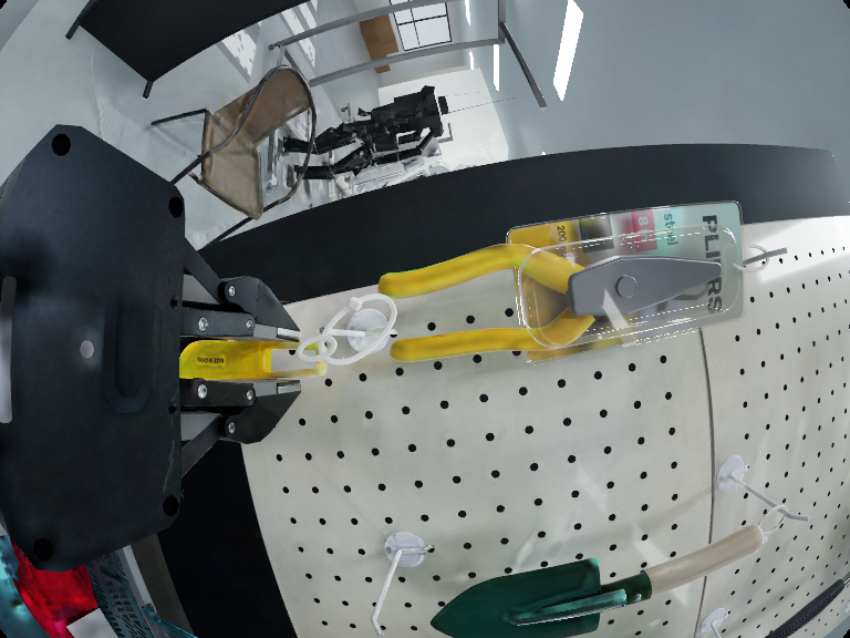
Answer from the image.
What's the left-right and up-down distance between where the gripper is pointing and the green trowel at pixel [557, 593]?
14.2 cm to the right / 13.0 cm down.
fingertips to the green trowel, forward component along the gripper's pointing direction only?
Roughly 2.6 cm.
